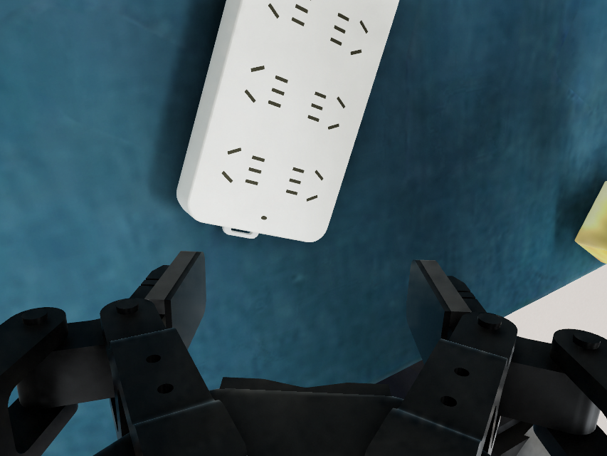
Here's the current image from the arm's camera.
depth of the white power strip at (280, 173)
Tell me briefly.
Maybe 261 mm.
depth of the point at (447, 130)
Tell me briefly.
Maybe 356 mm.
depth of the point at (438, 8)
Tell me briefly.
Maybe 320 mm.
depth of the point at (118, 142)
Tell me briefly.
Maybe 242 mm.
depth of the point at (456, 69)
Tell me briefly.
Maybe 343 mm.
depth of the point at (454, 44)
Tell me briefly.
Maybe 335 mm.
